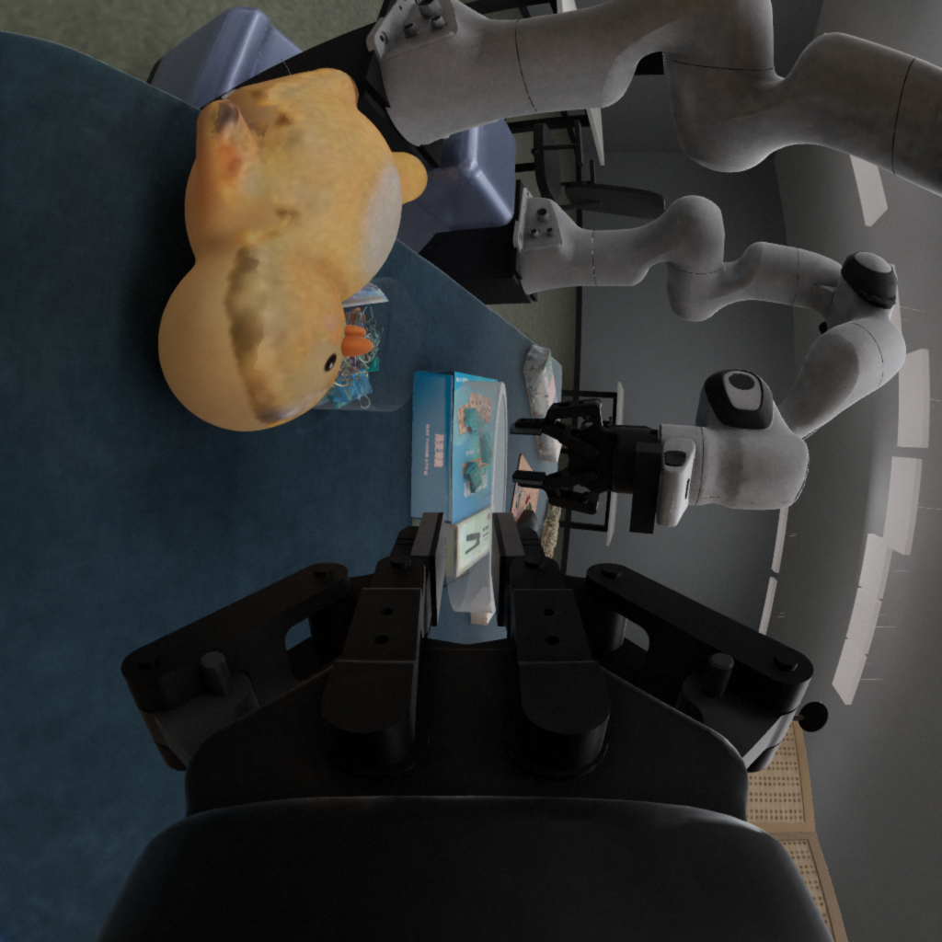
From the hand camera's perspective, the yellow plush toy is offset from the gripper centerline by 11 cm up.
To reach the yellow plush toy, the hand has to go left.
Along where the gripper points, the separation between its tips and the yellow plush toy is 7 cm.
